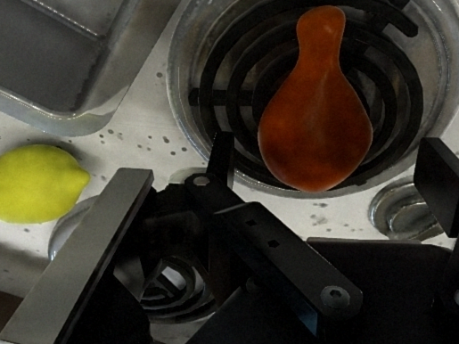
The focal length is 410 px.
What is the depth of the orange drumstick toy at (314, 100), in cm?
15.7
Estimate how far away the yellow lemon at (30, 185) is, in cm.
19.1
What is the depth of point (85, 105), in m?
0.197
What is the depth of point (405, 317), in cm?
7.9
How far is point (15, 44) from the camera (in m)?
0.213
